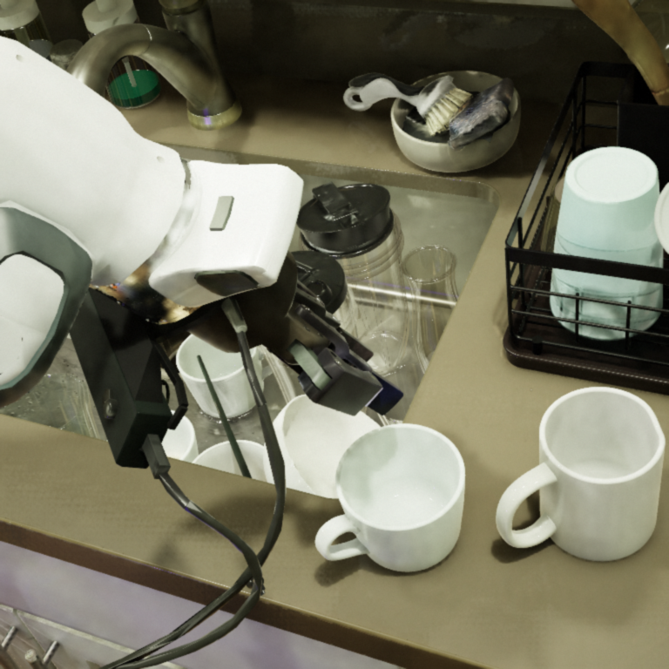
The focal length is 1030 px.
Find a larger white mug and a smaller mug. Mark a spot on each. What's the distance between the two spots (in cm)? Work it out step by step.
Larger white mug: pixel (616, 509), depth ≈ 67.0 cm
Smaller mug: pixel (409, 521), depth ≈ 75.7 cm
Gap across the image ≈ 13.0 cm
Depth gap = 75.7 - 67.0 = 8.7 cm
Distance = √(gap across the image² + depth gap²) = √(13.0² + 8.7²) = 15.6 cm
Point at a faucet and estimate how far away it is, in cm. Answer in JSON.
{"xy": [206, 82], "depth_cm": 111.9}
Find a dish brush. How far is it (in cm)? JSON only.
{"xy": [439, 111], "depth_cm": 104.1}
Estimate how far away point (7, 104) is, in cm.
46.5
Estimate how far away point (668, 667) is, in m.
0.66
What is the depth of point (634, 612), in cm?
68.8
